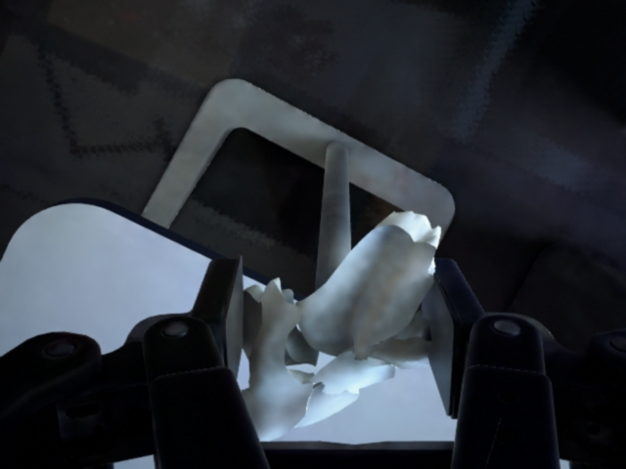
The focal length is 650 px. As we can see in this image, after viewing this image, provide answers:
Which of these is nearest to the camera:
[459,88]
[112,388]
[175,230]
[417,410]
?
[112,388]

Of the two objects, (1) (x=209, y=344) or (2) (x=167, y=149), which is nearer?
(1) (x=209, y=344)

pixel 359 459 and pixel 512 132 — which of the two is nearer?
pixel 359 459

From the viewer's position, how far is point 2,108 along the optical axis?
0.933 metres

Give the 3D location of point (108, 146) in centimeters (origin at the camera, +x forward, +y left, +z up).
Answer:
(95.0, 29.8, 12.9)

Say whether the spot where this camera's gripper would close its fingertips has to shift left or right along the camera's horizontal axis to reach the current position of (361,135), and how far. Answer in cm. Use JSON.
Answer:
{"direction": "right", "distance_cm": 6.5}

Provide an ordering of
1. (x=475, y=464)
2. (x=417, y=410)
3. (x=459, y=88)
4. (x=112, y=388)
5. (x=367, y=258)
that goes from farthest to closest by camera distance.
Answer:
(x=459, y=88) → (x=417, y=410) → (x=367, y=258) → (x=112, y=388) → (x=475, y=464)

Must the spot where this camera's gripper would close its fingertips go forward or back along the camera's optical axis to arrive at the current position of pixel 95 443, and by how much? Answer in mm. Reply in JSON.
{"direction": "back", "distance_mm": 54}

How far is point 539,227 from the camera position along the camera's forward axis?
0.989 metres

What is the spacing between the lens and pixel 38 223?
0.339 metres

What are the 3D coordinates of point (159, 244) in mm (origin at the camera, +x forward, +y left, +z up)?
(342, 80, -5)

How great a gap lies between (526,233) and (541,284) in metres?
0.090

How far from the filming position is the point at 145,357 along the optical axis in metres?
0.107

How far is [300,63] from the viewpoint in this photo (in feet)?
3.006

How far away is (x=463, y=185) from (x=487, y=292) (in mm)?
179

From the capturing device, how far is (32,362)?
0.342 feet

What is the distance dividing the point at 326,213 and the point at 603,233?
0.535 meters

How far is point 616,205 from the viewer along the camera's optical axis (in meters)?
0.979

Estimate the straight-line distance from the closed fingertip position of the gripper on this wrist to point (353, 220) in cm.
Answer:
82.4

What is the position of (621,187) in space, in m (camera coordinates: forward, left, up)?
(0.971, -0.458, 0.070)

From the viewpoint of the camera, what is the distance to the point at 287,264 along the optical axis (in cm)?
100.5

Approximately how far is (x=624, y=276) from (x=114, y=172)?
731mm

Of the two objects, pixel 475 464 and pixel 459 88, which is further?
pixel 459 88

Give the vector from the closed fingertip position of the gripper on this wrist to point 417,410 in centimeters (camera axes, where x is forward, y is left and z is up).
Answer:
(20.7, -5.4, -8.6)

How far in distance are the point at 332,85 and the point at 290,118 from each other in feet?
0.245

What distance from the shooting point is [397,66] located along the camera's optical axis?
3.013ft

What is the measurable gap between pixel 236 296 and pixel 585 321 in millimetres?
721
